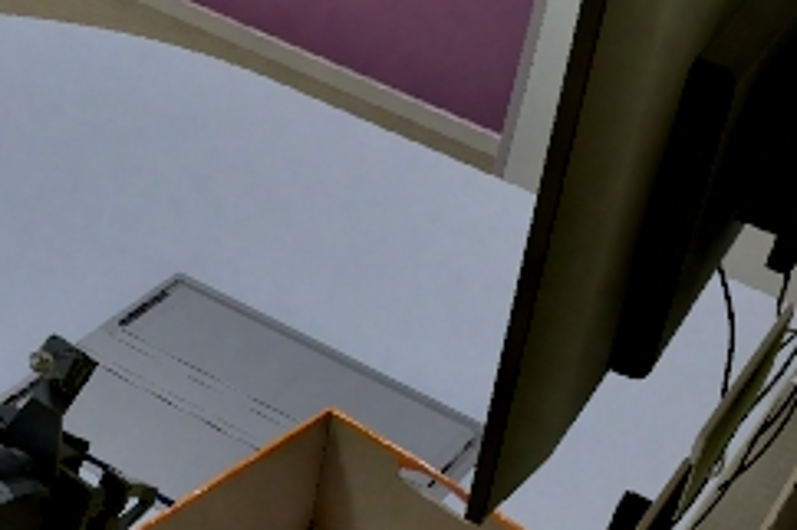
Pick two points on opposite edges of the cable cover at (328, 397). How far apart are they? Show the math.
Physical size ≈ 35.7 cm
Opposite edges: (151, 309), (454, 460)
Apparent size = √((454 − 151)² + (460 − 309)²) = 339 px
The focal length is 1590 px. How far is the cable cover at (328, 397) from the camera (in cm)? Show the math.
Depth = focal length × physical size ÷ apparent size = 1590 × 35.7 ÷ 339 = 167.4 cm
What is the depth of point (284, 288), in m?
1.72
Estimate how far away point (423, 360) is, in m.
1.66
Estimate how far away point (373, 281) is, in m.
1.76
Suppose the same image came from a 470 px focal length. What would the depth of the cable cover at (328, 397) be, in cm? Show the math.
Depth = focal length × physical size ÷ apparent size = 470 × 35.7 ÷ 339 = 49.5 cm
